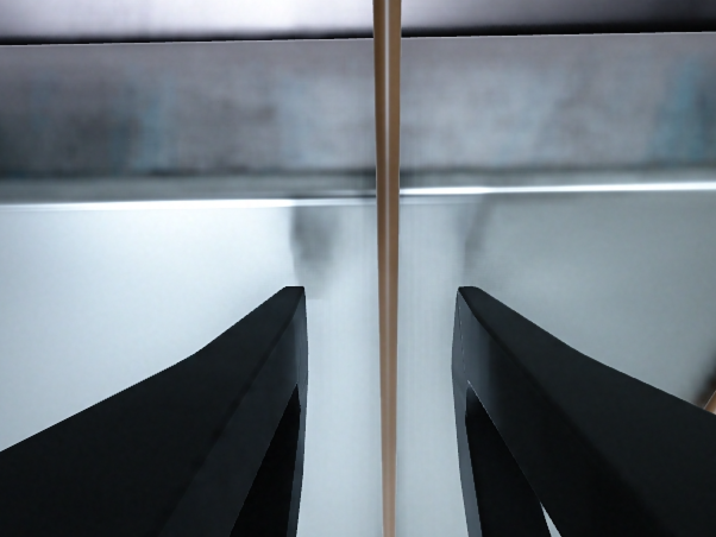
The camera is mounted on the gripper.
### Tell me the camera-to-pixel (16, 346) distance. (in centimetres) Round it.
About 12 cm from the camera.

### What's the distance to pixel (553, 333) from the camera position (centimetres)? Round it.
It's 12 cm away.

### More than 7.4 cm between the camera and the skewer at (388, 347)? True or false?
True.

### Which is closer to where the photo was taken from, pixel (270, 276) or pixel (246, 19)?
Pixel (270, 276) is the nearer one.

